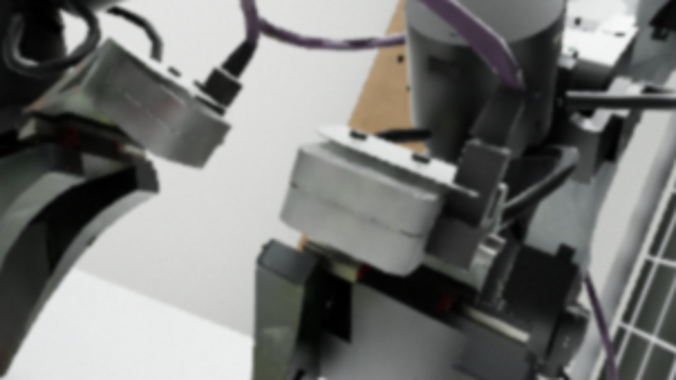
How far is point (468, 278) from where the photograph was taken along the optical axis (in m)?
0.215

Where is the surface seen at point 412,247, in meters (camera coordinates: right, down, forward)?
(0.019, 0.015, 0.172)

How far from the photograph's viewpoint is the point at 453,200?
0.178 m

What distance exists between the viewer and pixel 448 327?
209 millimetres

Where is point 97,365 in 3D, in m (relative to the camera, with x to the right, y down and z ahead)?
(-0.149, 0.107, 0.382)

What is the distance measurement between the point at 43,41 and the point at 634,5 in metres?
0.313

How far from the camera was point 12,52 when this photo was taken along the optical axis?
0.791 feet

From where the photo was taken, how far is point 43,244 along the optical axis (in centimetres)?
29.1

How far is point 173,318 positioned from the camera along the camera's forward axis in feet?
1.781

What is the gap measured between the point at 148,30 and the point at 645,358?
0.651 m

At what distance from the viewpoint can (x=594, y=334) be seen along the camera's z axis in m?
0.797

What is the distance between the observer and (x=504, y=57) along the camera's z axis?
17.3 centimetres

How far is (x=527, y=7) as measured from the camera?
0.232 meters

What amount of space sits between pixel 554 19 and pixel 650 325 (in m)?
0.625

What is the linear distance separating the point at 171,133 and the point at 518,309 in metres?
0.306

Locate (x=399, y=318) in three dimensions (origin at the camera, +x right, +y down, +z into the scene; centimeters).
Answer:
(1.9, 4.3, 22.1)

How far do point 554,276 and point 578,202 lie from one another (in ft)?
0.189

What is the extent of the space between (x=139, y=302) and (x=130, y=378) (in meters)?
0.164
